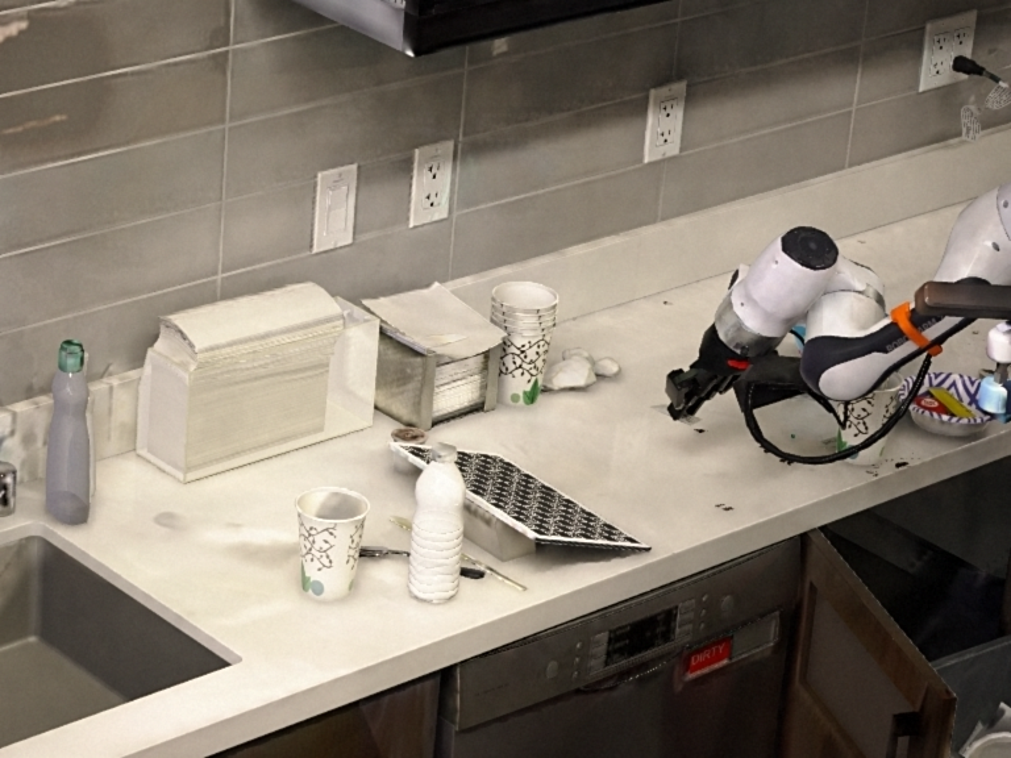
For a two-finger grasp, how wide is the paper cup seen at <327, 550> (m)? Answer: 0.07
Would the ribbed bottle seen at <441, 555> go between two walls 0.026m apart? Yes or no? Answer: No
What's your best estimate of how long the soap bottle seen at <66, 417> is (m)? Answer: 0.23
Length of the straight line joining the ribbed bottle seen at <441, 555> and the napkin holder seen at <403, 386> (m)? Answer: 0.49
